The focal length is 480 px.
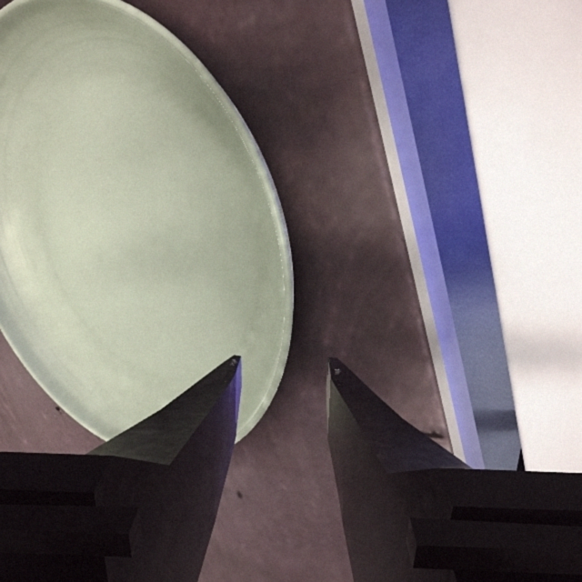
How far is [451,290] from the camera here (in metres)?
0.94

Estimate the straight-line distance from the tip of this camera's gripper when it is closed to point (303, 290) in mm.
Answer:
59

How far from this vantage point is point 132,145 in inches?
8.11

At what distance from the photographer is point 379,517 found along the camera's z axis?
0.08m

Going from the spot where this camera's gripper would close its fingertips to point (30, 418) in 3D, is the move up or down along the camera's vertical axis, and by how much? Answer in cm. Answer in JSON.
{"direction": "down", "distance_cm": 6.6}

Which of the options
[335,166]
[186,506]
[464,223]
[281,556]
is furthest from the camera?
[464,223]

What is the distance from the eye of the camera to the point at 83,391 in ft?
0.85

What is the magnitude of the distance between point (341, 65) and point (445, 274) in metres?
0.83

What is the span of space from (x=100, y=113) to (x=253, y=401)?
0.458 feet

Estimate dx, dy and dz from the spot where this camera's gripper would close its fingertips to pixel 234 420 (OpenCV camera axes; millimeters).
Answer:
(-13, 8, -15)

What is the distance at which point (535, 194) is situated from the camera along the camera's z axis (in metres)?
0.14

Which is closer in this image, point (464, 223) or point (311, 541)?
point (311, 541)

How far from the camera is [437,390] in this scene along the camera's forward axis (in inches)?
6.89

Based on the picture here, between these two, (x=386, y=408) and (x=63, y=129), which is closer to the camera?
(x=386, y=408)

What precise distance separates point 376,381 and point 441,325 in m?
0.03

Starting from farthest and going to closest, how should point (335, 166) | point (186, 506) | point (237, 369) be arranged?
point (335, 166)
point (237, 369)
point (186, 506)

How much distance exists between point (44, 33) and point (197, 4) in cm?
6.8

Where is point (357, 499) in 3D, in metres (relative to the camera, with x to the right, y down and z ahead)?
(0.013, 0.042, 0.097)

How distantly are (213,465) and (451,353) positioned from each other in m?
0.11

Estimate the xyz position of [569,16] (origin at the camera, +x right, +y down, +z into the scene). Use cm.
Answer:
(7.1, -6.9, 12.3)

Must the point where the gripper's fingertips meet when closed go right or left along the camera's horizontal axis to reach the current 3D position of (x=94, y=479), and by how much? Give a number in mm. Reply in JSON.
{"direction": "left", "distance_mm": 21}

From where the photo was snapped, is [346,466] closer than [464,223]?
Yes

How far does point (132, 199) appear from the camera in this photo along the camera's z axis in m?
0.22

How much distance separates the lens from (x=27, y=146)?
23.8cm

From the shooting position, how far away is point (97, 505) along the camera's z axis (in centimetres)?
5.6

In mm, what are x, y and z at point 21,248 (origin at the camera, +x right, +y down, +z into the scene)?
(-146, -23, 262)

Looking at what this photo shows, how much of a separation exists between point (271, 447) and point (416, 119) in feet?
2.58
